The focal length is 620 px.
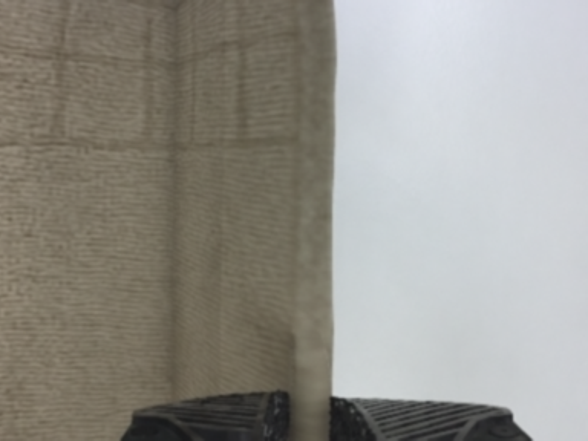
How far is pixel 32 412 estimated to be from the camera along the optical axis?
212mm

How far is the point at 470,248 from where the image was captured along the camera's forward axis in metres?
0.318

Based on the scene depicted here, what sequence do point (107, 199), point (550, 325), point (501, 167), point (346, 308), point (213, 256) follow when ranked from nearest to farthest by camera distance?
point (213, 256) → point (107, 199) → point (346, 308) → point (501, 167) → point (550, 325)

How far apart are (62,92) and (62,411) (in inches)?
4.39

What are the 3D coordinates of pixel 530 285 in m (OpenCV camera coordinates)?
(0.129, 0.035, 0.341)

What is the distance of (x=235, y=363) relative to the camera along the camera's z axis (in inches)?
7.32

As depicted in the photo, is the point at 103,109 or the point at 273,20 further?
the point at 103,109

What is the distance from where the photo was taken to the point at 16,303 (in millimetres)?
208

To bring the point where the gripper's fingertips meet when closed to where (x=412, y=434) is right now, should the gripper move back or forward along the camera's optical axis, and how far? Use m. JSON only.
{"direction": "back", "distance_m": 0.051}

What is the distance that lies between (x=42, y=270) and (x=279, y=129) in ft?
0.324

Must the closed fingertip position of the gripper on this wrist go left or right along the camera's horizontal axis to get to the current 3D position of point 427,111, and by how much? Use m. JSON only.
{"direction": "right", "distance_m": 0.061}

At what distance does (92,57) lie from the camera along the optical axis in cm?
21.5

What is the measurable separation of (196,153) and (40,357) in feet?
0.293

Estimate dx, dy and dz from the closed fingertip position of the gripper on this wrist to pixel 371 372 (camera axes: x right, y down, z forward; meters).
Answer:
(0.033, 0.024, 0.133)

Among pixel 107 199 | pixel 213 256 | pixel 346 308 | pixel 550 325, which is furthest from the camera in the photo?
pixel 550 325

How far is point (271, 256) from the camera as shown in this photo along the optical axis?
17.8 centimetres

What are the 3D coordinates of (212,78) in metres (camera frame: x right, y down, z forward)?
(-0.027, -0.046, 0.200)

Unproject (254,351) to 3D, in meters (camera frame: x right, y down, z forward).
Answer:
(-0.011, 0.038, 0.177)

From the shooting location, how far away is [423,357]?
1.002 ft

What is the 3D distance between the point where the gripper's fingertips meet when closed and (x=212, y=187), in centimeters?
7.8

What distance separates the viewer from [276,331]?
6.57 inches

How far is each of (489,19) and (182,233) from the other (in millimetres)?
202

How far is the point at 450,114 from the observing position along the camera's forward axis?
12.13 inches

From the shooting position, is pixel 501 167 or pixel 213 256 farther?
pixel 501 167

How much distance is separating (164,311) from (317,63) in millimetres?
110

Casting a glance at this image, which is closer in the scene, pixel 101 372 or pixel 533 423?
pixel 101 372

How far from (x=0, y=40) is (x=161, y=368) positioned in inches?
4.99
